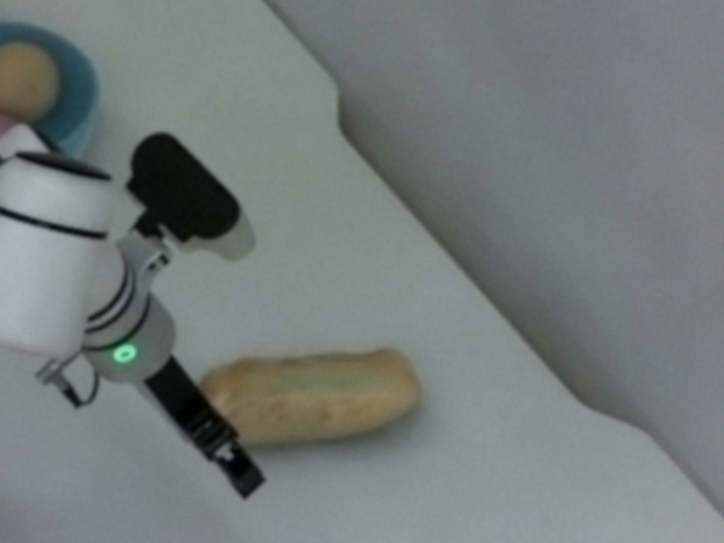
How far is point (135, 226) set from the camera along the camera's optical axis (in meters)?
3.901

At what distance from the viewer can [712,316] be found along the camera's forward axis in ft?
13.640

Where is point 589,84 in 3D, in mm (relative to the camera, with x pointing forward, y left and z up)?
(4198, -148, 121)

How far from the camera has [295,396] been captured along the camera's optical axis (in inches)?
167.84

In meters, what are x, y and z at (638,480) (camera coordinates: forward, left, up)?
(4.272, -0.183, -0.139)

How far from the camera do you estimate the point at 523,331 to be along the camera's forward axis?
442.8 centimetres

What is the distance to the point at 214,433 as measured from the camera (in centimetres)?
398.7

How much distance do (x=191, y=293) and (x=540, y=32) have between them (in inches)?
13.12

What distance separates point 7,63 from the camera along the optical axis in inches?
175.32

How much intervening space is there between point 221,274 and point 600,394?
10.87 inches

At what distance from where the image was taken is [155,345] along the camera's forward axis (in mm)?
3910

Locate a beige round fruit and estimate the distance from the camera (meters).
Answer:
(21, 69), 4.453 meters

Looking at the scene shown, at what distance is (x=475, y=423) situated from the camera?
4310 millimetres
